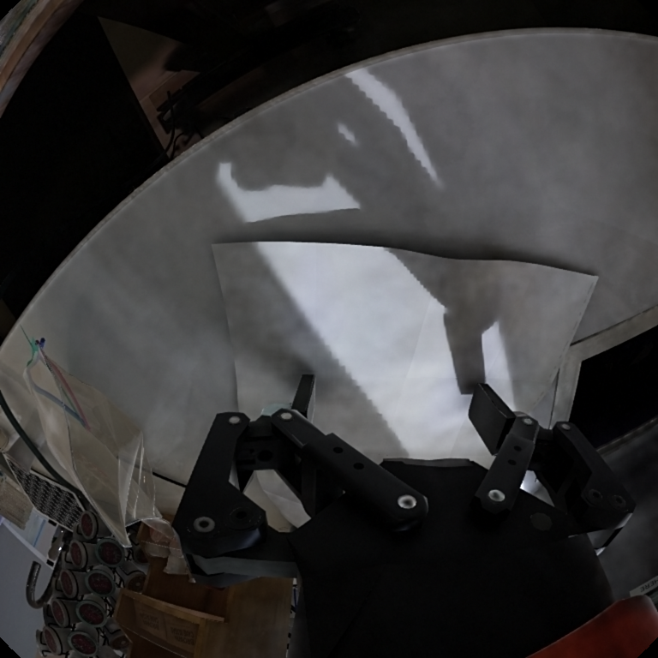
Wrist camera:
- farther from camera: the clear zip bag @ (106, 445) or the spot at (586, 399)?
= spot at (586, 399)
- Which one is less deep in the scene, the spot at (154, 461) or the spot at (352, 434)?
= spot at (352, 434)
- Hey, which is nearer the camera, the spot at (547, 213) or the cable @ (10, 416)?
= spot at (547, 213)
